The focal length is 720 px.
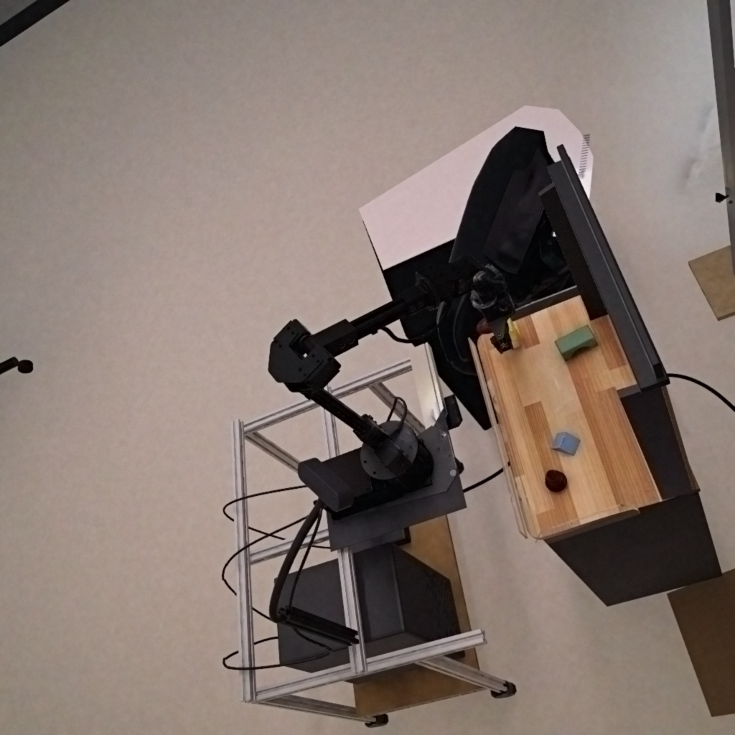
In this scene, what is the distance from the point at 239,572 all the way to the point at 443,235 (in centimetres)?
80.3

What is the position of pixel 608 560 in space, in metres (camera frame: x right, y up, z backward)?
(0.420, -0.337, -1.258)

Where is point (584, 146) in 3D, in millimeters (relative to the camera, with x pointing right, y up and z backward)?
(447, 454, -1486)

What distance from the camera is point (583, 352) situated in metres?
1.219

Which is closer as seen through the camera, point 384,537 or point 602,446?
point 602,446

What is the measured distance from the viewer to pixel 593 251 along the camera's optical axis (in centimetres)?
86.7

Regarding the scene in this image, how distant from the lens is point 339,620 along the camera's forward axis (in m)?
1.267

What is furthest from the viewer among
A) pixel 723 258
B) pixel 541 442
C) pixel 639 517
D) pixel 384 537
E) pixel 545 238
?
pixel 723 258

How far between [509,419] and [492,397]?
55mm

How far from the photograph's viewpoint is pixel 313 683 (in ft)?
3.850

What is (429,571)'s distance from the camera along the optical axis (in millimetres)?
1416

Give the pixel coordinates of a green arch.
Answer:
[584, 339]

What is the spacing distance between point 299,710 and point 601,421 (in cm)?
76.1

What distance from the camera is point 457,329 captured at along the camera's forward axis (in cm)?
143.9

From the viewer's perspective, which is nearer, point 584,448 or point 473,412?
point 584,448

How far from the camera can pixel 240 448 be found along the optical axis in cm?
145.8

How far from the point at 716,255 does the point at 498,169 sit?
636mm

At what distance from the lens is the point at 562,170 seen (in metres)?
0.947
